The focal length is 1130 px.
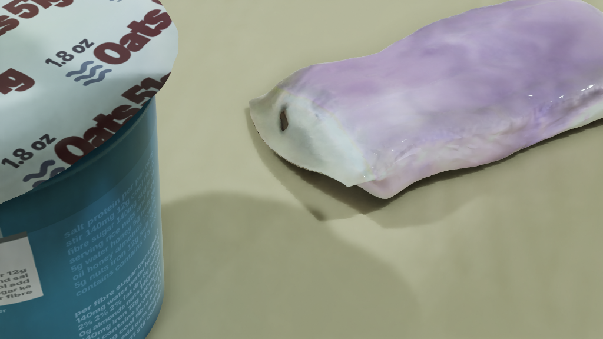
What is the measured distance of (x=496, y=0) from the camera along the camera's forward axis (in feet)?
1.377

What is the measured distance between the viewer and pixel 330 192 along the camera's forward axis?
0.345m

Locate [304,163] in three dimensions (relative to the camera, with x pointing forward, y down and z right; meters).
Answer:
(0.341, -0.002, 0.001)

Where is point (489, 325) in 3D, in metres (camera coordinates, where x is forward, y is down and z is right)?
(0.304, 0.042, 0.050)

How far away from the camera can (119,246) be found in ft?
0.890

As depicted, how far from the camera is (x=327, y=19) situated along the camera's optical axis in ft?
1.359

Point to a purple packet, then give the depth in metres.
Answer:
[543,56], 0.360 metres

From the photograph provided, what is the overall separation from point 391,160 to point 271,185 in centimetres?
4.4

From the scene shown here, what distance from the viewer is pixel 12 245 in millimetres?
248

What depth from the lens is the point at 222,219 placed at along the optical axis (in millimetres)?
338

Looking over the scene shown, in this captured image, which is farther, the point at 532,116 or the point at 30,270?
the point at 532,116

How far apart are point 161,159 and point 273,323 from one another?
0.078 m

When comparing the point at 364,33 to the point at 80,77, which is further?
the point at 364,33

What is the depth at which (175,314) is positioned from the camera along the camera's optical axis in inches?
12.23

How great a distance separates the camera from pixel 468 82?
34.8cm

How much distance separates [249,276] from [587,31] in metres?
0.138

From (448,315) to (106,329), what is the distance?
0.092 meters

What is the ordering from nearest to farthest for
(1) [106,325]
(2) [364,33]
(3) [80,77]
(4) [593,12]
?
(3) [80,77] → (1) [106,325] → (4) [593,12] → (2) [364,33]
